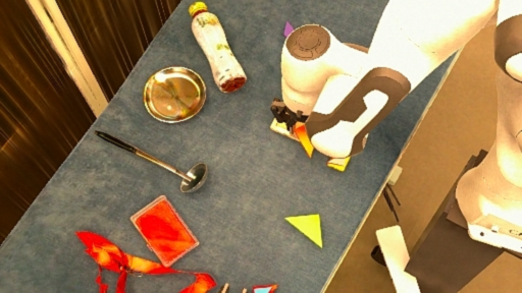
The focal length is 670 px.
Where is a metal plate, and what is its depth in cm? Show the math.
Location: (178, 95)
Edges: (144, 94), (205, 94)
Span in the image = 205 − 144 = 61 px
Physical span ≈ 13.3 cm
Depth = focal length × physical span / span in the image = 670 × 13.3 / 61 = 146.1 cm
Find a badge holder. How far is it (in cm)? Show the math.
Location: (155, 227)
Edges: (145, 206), (182, 256)
Span in the image = √((182 − 145)² + (256 − 206)²) = 62 px
Physical span ≈ 12.9 cm
Depth = focal length × physical span / span in the image = 670 × 12.9 / 62 = 139.4 cm
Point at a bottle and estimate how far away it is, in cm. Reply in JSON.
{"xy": [224, 78], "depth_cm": 139.1}
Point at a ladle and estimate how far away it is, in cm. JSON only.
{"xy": [192, 178], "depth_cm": 136.5}
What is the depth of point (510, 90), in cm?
101.6
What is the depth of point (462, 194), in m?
1.298
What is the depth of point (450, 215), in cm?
130.5
